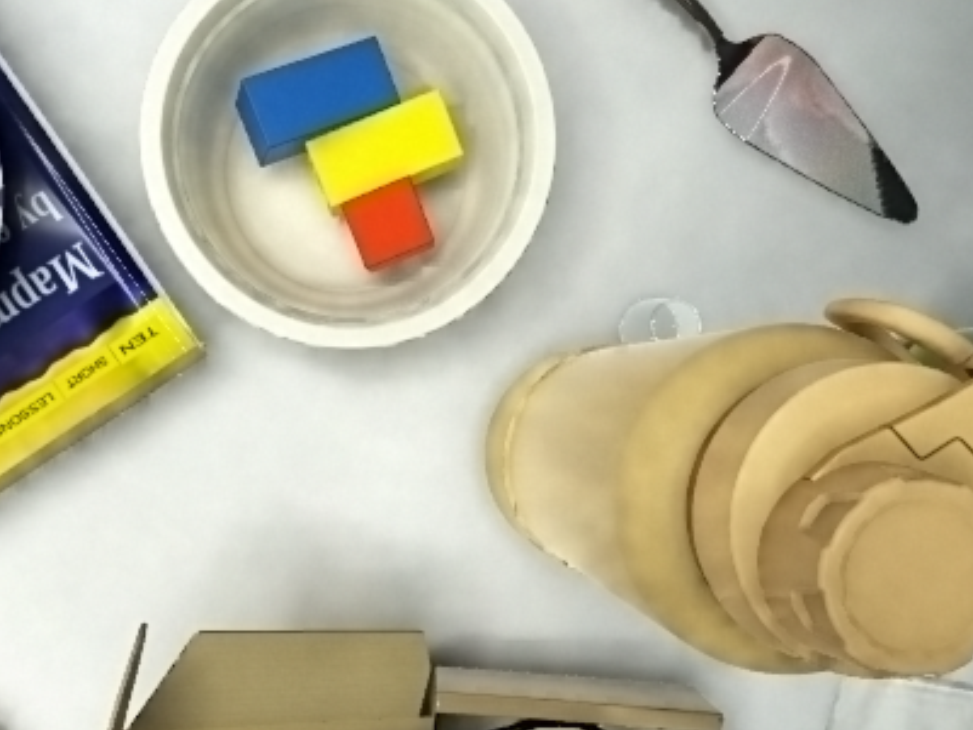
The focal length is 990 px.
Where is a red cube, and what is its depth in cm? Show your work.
Location: (394, 204)
Endpoints: (374, 189), (402, 260)
Size in the image = √((402 − 374)² + (260 − 189)²) = 76 px
Actual size ≈ 3.0 cm
Depth = focal length × actual size / size in the image = 990 × 3.0 / 76 = 39.1 cm
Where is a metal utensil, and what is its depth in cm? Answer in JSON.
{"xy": [814, 141], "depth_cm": 44.0}
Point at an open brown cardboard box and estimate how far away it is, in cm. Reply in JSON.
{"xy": [248, 709], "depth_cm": 36.8}
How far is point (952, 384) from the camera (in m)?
0.210
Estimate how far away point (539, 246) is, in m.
0.437
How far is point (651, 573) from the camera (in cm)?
24.4
